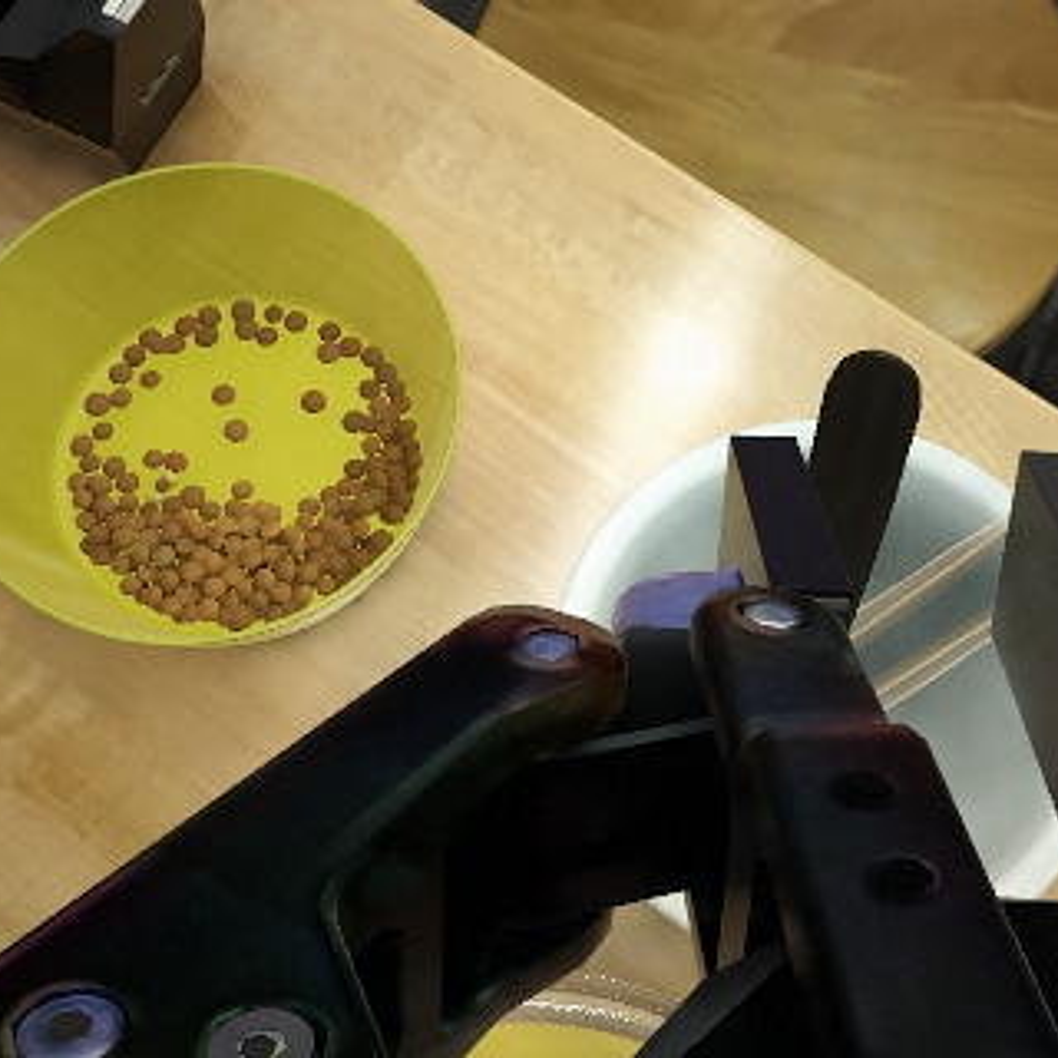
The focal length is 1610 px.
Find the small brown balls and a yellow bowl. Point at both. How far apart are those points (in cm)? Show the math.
Small brown balls: at (328, 335), depth ≈ 41.8 cm
Yellow bowl: at (170, 262), depth ≈ 40.8 cm
Gap in the image plane ≈ 4.2 cm
Depth gap = 41.8 − 40.8 = 1.0 cm
Total distance = √(gap in the image plane² + depth gap²) = √(4.2² + 1.0²) = 4.3 cm
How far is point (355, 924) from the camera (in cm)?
9.8
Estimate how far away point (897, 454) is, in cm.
24.2
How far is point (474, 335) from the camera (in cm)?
42.5
